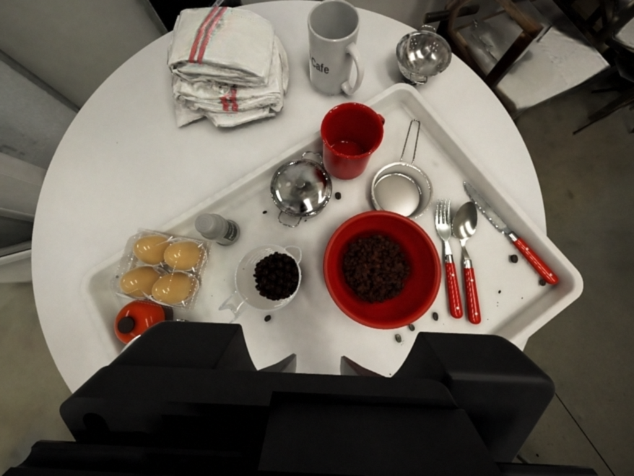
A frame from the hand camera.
Question: If we only count the gripper's forward direction, how far is the red handled spoon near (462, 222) from the fingertips? (Unit: inches)
Answer: about 9.1 in

Question: whats the distance gripper tips -> the light grey mug near (327, 61)
(Unit: inches)
Answer: about 16.7 in

Question: You're trying to reach the clear measuring cup near (241, 298). Move left or right?
Answer: left

Question: How distant is the egg carton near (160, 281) from the gripper fingertips? (Unit: inches)
Answer: about 9.5 in

Question: Looking down the gripper's axis, how far ahead of the tips is the red bowl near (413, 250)? (Unit: inches)
Answer: about 7.4 in

Question: Compute the lateral displacement of the red bowl from the center of the fingertips. (Unit: inches)
Answer: right 5.7 in

Question: What distance lies between the spot at pixel (500, 215) and the tips of the gripper? (Unit: inches)
Answer: about 15.4 in

Question: Sideways distance, fingertips to the red handled spoon? (Unit: inches)
Answer: right 9.4 in

